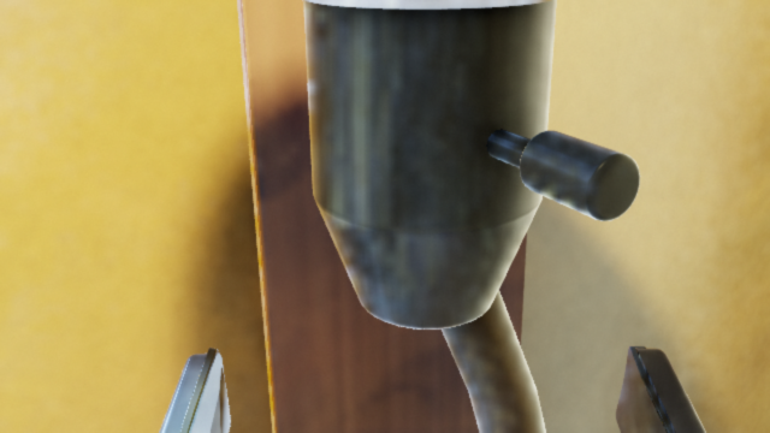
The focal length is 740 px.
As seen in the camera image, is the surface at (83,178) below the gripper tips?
No.
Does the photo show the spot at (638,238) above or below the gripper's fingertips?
In the photo, the spot at (638,238) is above the gripper's fingertips.
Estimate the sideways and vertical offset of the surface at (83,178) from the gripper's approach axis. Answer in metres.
It's 0.167 m left and 0.061 m down.
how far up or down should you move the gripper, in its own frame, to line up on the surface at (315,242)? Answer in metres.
Go 0.125 m down.
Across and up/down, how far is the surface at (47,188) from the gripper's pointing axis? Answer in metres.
Shift 0.182 m left and 0.062 m down.
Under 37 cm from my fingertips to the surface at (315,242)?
Yes
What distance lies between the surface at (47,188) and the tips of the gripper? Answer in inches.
It measures 11.0 in.
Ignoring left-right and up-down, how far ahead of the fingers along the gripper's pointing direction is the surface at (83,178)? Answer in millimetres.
It's 212 mm.
